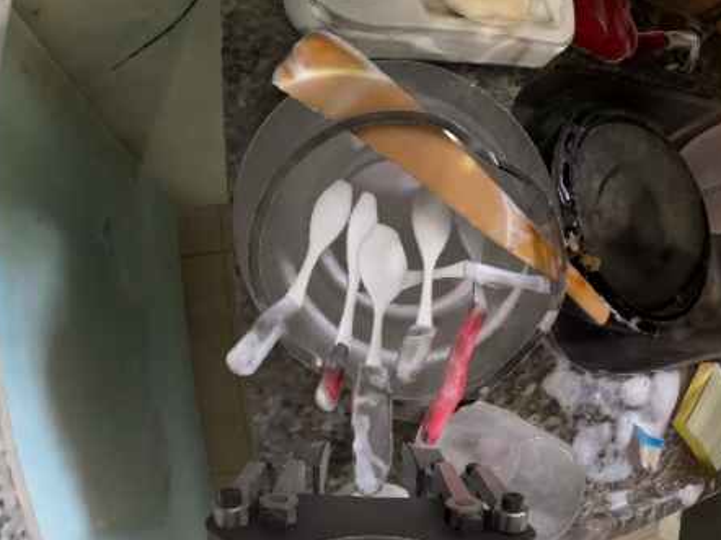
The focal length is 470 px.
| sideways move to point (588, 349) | right by 10in |
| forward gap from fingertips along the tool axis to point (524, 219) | 3in |
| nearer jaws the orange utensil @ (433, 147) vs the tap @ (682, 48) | the orange utensil |
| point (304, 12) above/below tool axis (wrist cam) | up by 11in |
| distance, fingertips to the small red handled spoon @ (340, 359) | 2in |
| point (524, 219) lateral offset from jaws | right by 4in |
